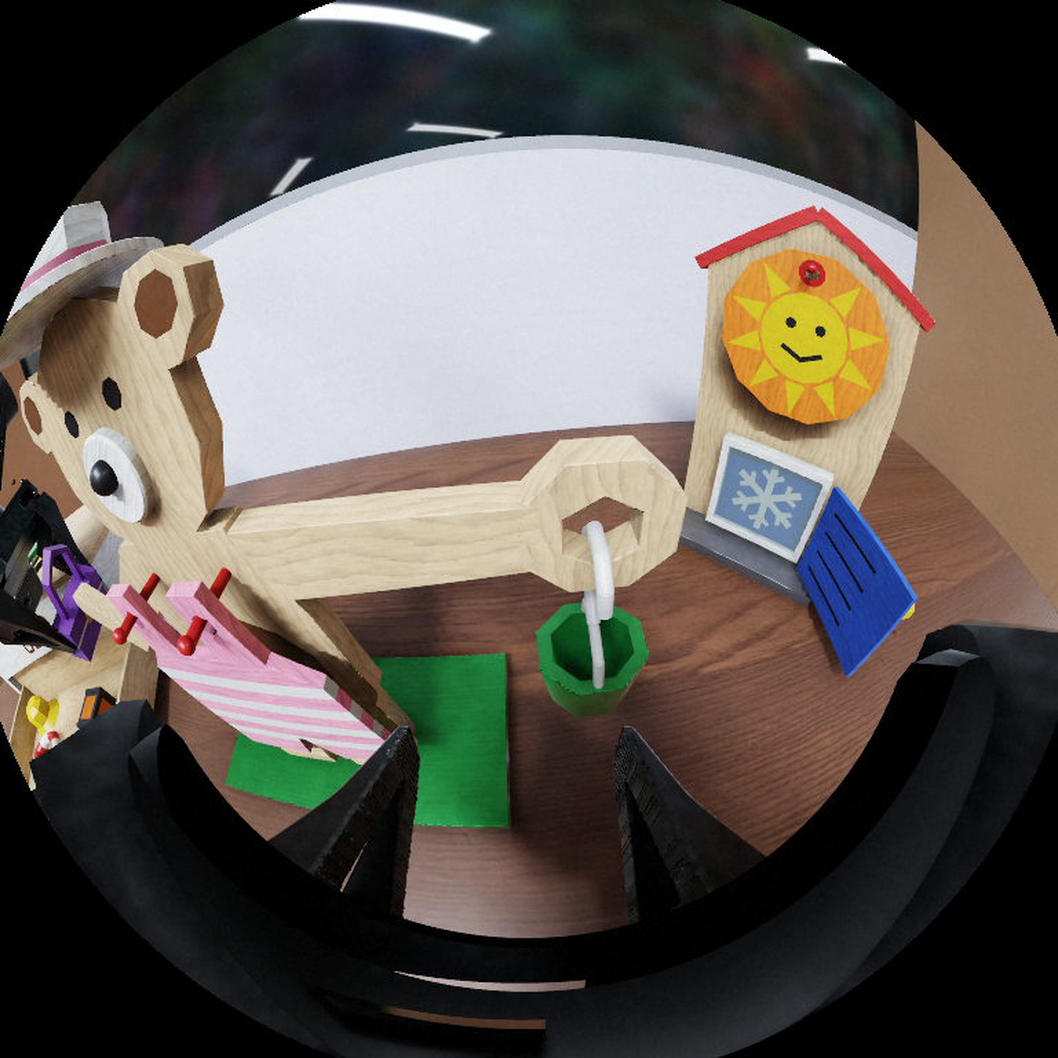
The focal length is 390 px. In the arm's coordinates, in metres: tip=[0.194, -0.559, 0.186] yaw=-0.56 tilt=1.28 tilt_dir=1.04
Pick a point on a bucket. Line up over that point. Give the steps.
Bucket: at (569, 649)
Where the gripper would land: (540, 803)
Gap right in the image ≈ 0.019 m
Gap up in the image ≈ 0.056 m
Image right, in the arm's axes = (cos(yaw), sin(yaw)) = (cos(-0.56), sin(-0.56)) = (0.847, -0.531)
Image up, in the arm's axes = (-sin(yaw), cos(yaw)) = (0.531, 0.847)
Move = gap right * image right + gap up * image up = 0.019 * (0.847, -0.531) + 0.056 * (0.531, 0.847) = (0.046, 0.037) m
Target = tip + move = (0.194, -0.559) + (0.046, 0.037) = (0.240, -0.522) m
Length of the move = sqrt(0.046^2 + 0.037^2) = 0.059 m
Already lined up (within 0.02 m)? 0.059 >= 0.02, so no
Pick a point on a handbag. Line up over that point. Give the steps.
Handbag: at (91, 572)
Where the gripper would land: (540, 803)
Gap right in the image ≈ -0.315 m
Gap up in the image ≈ 0.058 m
Image right, in the arm's axes = (cos(yaw), sin(yaw)) = (cos(-0.56), sin(-0.56)) = (0.847, -0.531)
Image up, in the arm's axes = (-sin(yaw), cos(yaw)) = (0.531, 0.847)
Move = gap right * image right + gap up * image up = -0.315 * (0.847, -0.531) + 0.058 * (0.531, 0.847) = (-0.236, 0.216) m
Target = tip + move = (0.194, -0.559) + (-0.236, 0.216) = (-0.042, -0.343) m
Length of the move = sqrt((-0.236)^2 + 0.216^2) = 0.320 m
Already lined up (within 0.02 m)? 0.320 >= 0.02, so no
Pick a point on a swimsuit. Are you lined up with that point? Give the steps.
Swimsuit: at (284, 707)
Where the gripper would land: (540, 803)
Gap right in the image ≈ -0.099 m
Gap up in the image ≈ 0.012 m
Image right, in the arm's axes = (cos(yaw), sin(yaw)) = (cos(-0.56), sin(-0.56)) = (0.847, -0.531)
Image up, in the arm's axes = (-sin(yaw), cos(yaw)) = (0.531, 0.847)
Move = gap right * image right + gap up * image up = -0.099 * (0.847, -0.531) + 0.012 * (0.531, 0.847) = (-0.077, 0.063) m
Target = tip + move = (0.194, -0.559) + (-0.077, 0.063) = (0.117, -0.496) m
Length of the move = sqrt((-0.077)^2 + 0.063^2) = 0.099 m
Lined up (within 0.02 m)? 0.099 >= 0.02, so no
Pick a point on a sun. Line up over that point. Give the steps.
Sun: at (801, 332)
Where the gripper would land: (540, 803)
Gap right in the image ≈ 0.179 m
Gap up in the image ≈ 0.178 m
Image right, in the arm's axes = (cos(yaw), sin(yaw)) = (cos(-0.56), sin(-0.56)) = (0.847, -0.531)
Image up, in the arm's axes = (-sin(yaw), cos(yaw)) = (0.531, 0.847)
Move = gap right * image right + gap up * image up = 0.179 * (0.847, -0.531) + 0.178 * (0.531, 0.847) = (0.246, 0.056) m
Target = tip + move = (0.194, -0.559) + (0.246, 0.056) = (0.440, -0.503) m
Length of the move = sqrt(0.246^2 + 0.056^2) = 0.252 m
Already lined up (within 0.02 m)? 0.252 >= 0.02, so no
